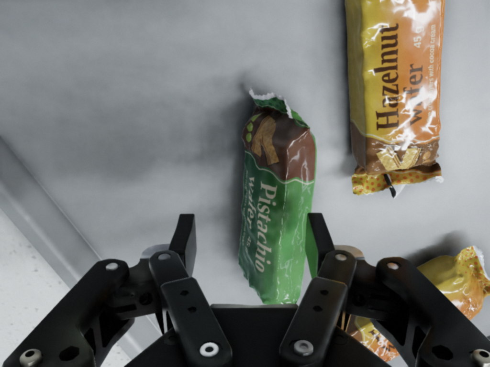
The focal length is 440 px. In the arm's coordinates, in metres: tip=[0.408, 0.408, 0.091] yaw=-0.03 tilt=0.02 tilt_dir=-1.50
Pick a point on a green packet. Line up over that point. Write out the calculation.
Green packet: at (294, 170)
Where the gripper would land: (250, 206)
Gap right in the picture ≈ 0.021 m
Gap up in the picture ≈ 0.028 m
Picture right, in the arm's axes = (cos(yaw), sin(yaw)) = (cos(-0.03), sin(-0.03)) = (1.000, -0.030)
Picture up, in the arm's axes = (-sin(yaw), cos(yaw)) = (0.030, 1.000)
Move = gap right · picture right + gap up · picture up = 0.021 · (1.000, -0.030) + 0.028 · (0.030, 1.000) = (0.022, 0.027) m
New position = tip + move = (0.408, 0.408) + (0.022, 0.027) = (0.430, 0.435) m
Distance to move = √(0.022² + 0.027²) = 0.035 m
Lined up before moving (within 0.02 m)? 0.035 ≥ 0.02, so no
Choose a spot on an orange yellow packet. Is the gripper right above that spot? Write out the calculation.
Orange yellow packet: at (397, 145)
Where the gripper would land: (250, 206)
Gap right in the picture ≈ 0.074 m
Gap up in the picture ≈ 0.036 m
Picture right, in the arm's axes = (cos(yaw), sin(yaw)) = (cos(-0.03), sin(-0.03)) = (1.000, -0.030)
Picture up, in the arm's axes = (-sin(yaw), cos(yaw)) = (0.030, 1.000)
Move = gap right · picture right + gap up · picture up = 0.074 · (1.000, -0.030) + 0.036 · (0.030, 1.000) = (0.075, 0.034) m
New position = tip + move = (0.408, 0.408) + (0.075, 0.034) = (0.483, 0.442) m
Distance to move = √(0.075² + 0.034²) = 0.082 m
Lined up (within 0.02 m)? 0.082 ≥ 0.02, so no
